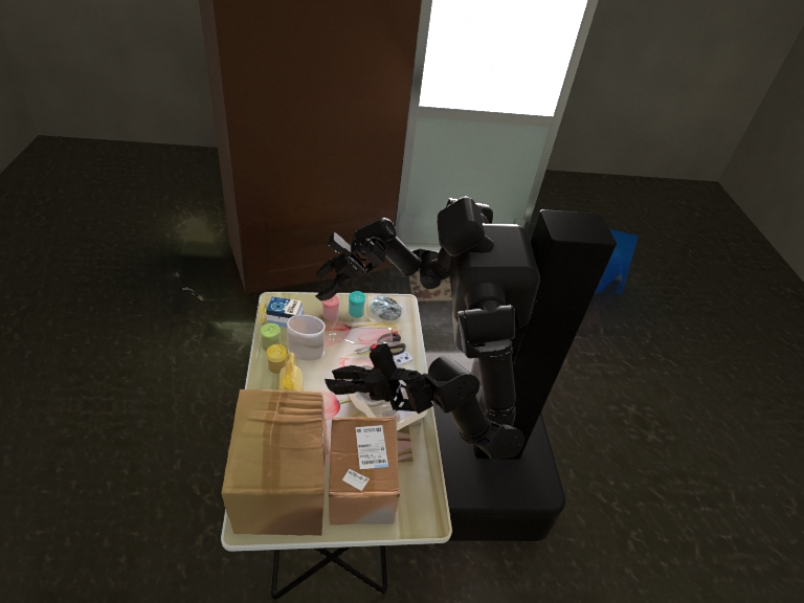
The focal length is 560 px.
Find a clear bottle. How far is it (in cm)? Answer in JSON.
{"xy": [363, 338], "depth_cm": 191.6}
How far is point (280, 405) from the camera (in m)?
1.466
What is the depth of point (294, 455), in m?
1.364
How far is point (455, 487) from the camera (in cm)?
200.8
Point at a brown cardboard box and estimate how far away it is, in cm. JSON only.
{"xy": [355, 461], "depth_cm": 144.2}
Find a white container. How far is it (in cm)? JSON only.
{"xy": [305, 344], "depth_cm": 182.4}
